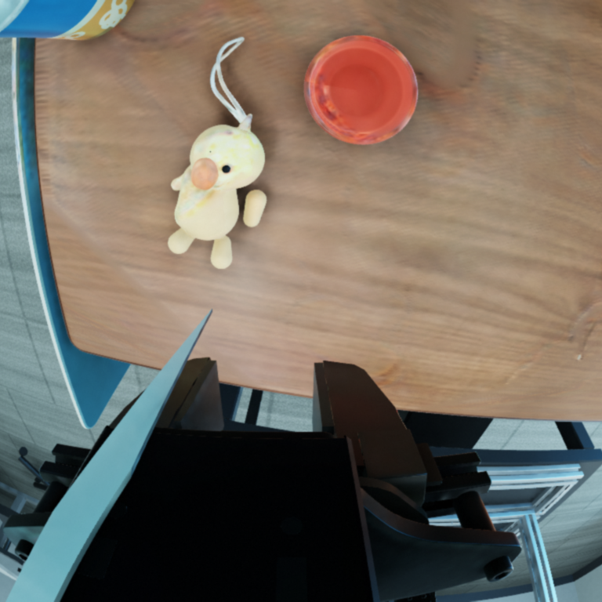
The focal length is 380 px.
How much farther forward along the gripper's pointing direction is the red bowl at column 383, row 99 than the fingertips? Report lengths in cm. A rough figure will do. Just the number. 9
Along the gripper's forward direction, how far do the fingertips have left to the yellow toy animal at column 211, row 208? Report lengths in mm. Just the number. 82
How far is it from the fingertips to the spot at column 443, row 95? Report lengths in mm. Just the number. 160
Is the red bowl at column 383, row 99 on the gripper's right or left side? right
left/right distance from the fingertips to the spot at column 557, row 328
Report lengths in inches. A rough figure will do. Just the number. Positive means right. 8
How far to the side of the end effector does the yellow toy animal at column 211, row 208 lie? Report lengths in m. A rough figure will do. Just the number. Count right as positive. -0.03
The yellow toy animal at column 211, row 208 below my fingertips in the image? no
